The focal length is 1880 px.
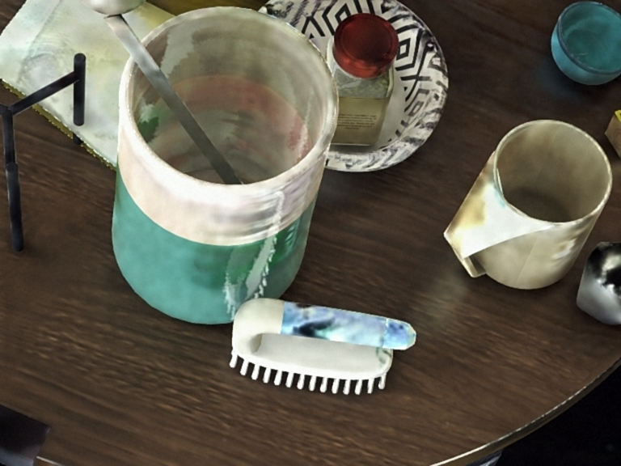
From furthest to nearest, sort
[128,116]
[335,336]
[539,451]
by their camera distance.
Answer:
[539,451]
[335,336]
[128,116]

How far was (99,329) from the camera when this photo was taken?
1.25 meters

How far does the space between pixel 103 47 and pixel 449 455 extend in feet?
1.23

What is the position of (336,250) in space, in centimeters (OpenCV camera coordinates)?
(1.8, 1.2, 129.4)

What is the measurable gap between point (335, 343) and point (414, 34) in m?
0.24

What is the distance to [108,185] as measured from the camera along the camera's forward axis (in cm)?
129.7

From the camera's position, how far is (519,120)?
1.36m

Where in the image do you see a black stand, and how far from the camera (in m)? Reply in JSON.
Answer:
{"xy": [10, 162], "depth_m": 1.190}

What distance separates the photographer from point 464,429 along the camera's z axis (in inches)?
49.00

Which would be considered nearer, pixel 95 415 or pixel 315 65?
pixel 315 65

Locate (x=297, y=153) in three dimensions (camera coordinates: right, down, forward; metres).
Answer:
(-0.008, -0.052, 1.227)

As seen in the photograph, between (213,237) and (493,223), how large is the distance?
193 millimetres

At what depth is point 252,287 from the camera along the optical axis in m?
1.22

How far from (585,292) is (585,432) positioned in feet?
3.71

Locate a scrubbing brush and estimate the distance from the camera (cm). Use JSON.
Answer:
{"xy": [299, 324], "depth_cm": 119.3}

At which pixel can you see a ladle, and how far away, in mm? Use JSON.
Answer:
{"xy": [187, 120], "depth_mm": 1157}

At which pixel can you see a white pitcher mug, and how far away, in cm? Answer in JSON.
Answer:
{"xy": [496, 235], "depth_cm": 121.3}

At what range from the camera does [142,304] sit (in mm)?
1260

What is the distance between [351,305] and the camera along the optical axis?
4.188ft

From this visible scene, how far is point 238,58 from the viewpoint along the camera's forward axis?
3.886ft

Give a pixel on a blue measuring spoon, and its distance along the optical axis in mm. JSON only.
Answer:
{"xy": [595, 64], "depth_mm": 1384}

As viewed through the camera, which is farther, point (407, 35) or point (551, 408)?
point (407, 35)
